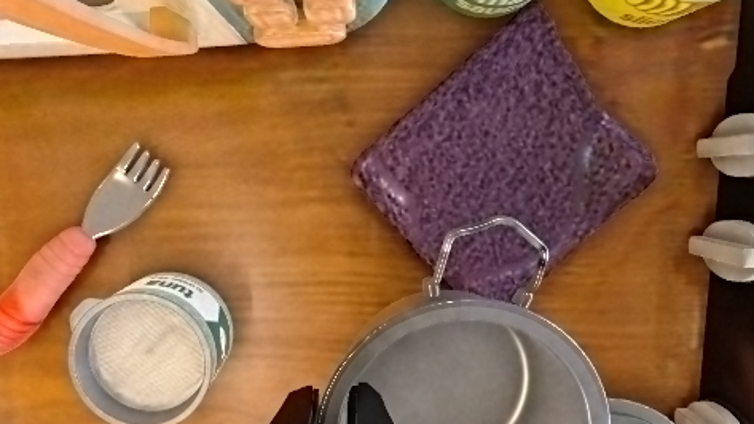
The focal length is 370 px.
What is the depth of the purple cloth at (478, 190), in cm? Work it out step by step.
Real span ≈ 11.0 cm
Endpoints: (413, 248), (592, 91)
Span in the image = √((592 − 413)² + (248 − 91)²) = 238 px
Depth = focal length × real span ÷ span in the image = 370 × 11.0 ÷ 238 = 17.1 cm
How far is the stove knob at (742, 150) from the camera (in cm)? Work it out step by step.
Real span ≈ 2.8 cm
Endpoints: (742, 113), (742, 176)
Span in the image = 176 − 113 = 63 px
Depth = focal length × real span ÷ span in the image = 370 × 2.8 ÷ 63 = 16.4 cm
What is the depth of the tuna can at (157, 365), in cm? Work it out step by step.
Real span ≈ 6.5 cm
Endpoints: (128, 287), (179, 422)
Span in the image = √((179 − 128)² + (422 − 287)²) = 144 px
Depth = focal length × real span ÷ span in the image = 370 × 6.5 ÷ 144 = 16.7 cm
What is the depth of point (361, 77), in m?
0.179
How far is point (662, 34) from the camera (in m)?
0.176
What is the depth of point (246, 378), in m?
0.198
